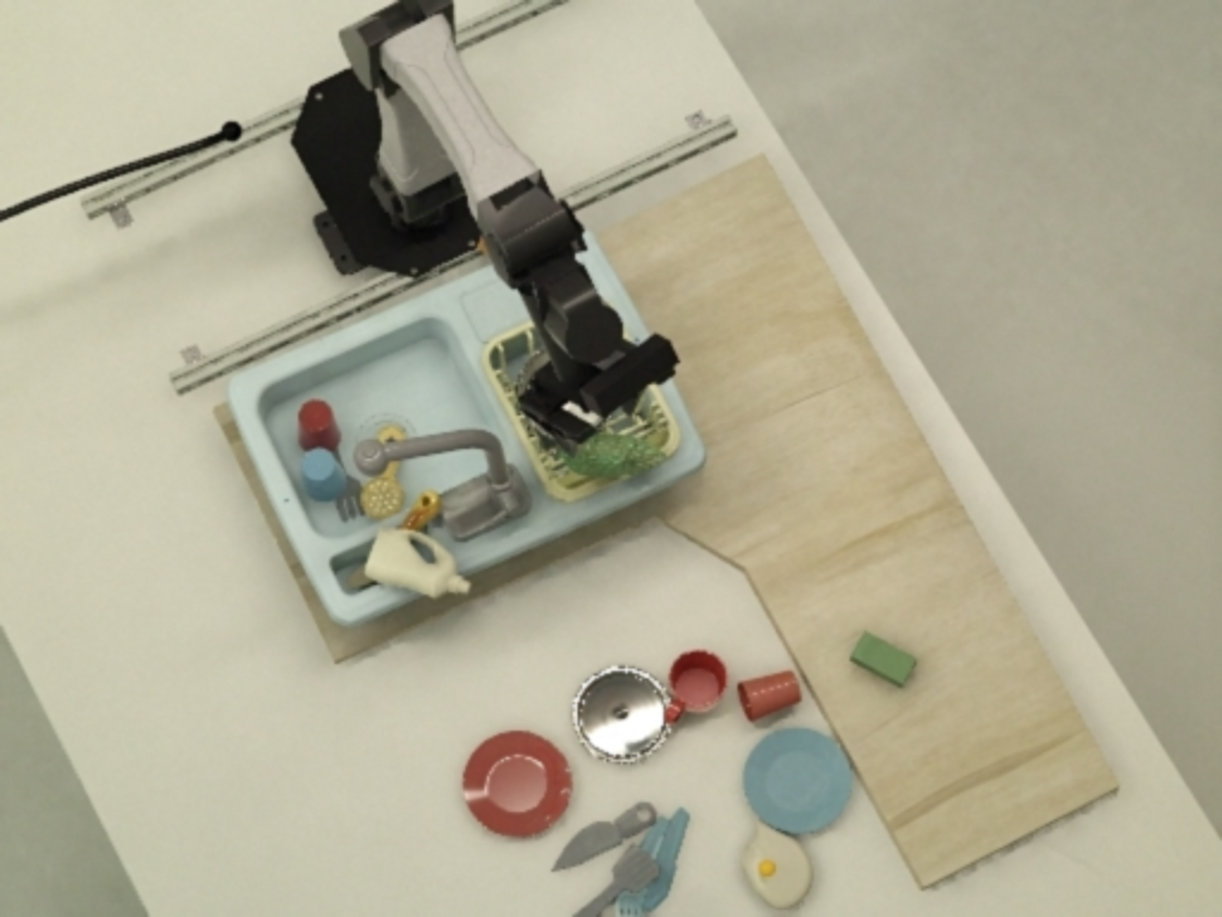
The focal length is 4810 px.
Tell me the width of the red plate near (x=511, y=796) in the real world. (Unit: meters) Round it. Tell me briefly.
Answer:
Approximately 0.1m.
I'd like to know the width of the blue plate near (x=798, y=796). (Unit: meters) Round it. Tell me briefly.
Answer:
0.1m, roughly.
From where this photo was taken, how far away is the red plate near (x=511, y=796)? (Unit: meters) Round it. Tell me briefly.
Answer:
4.6m.
